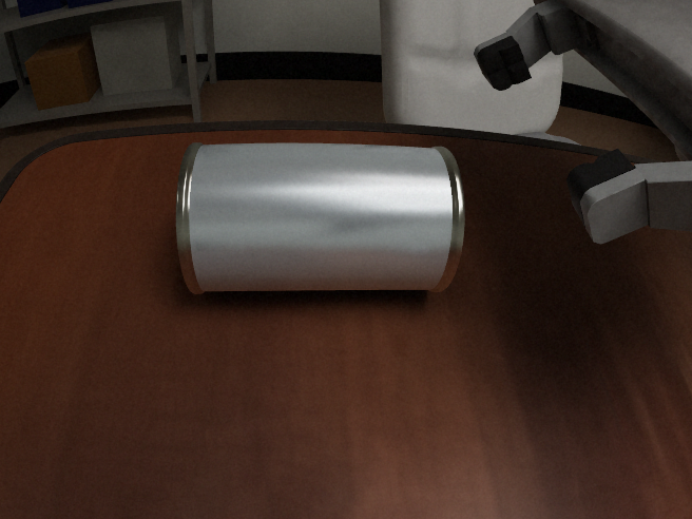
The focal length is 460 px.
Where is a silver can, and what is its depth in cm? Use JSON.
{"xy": [333, 215], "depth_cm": 13.3}
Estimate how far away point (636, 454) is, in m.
0.136
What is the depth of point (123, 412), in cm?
13.4
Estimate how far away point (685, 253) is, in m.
0.213
